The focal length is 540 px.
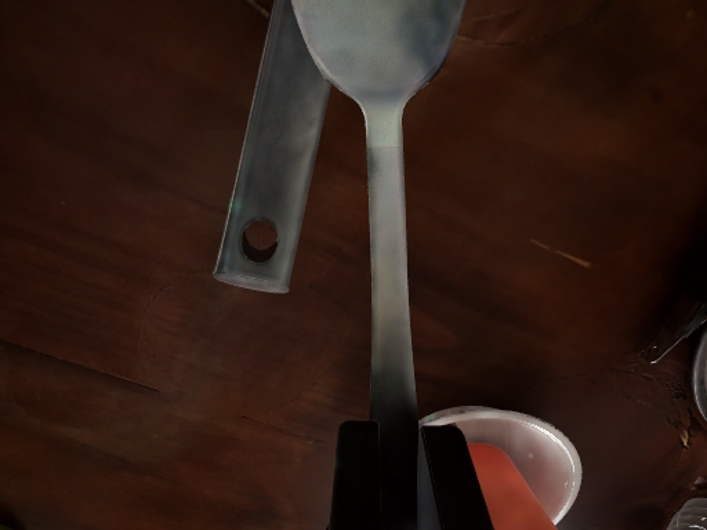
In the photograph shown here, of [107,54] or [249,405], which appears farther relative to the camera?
[249,405]

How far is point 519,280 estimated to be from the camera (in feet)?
0.97

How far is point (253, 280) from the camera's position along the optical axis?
164 mm

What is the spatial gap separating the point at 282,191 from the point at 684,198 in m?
0.23

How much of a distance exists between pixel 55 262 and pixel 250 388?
127 millimetres

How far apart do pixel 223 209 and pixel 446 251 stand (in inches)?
4.62

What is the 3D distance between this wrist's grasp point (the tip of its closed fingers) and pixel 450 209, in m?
0.19

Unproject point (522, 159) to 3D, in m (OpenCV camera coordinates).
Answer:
(0.082, -0.052, 0.261)

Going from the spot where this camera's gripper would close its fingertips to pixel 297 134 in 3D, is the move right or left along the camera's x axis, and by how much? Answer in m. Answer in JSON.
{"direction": "left", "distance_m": 0.024}

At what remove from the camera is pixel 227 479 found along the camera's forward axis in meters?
0.36

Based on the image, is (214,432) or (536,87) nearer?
(536,87)

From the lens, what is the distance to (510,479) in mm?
316

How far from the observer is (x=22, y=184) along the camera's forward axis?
10.01 inches

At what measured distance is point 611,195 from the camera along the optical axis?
0.27 metres

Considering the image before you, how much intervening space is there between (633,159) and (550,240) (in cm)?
5.5

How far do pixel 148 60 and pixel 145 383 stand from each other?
0.18 meters

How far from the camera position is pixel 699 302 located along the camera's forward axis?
28.8 centimetres

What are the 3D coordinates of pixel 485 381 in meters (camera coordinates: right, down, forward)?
(0.081, 0.072, 0.330)

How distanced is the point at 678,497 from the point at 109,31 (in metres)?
0.47

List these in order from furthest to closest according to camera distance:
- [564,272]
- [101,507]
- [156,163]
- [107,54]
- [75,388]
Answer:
[101,507] > [75,388] > [564,272] > [156,163] > [107,54]

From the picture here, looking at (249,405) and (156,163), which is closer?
(156,163)

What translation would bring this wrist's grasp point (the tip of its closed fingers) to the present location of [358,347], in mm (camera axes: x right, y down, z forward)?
(-5, 13, 218)

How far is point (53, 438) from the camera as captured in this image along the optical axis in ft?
1.09

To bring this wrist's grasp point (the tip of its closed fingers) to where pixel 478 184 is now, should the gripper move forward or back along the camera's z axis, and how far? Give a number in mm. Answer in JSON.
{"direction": "forward", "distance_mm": 173}

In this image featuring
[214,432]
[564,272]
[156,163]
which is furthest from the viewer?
[214,432]

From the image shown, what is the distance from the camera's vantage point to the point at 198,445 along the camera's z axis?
0.34 m

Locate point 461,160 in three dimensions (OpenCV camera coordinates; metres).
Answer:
(0.053, -0.051, 0.260)
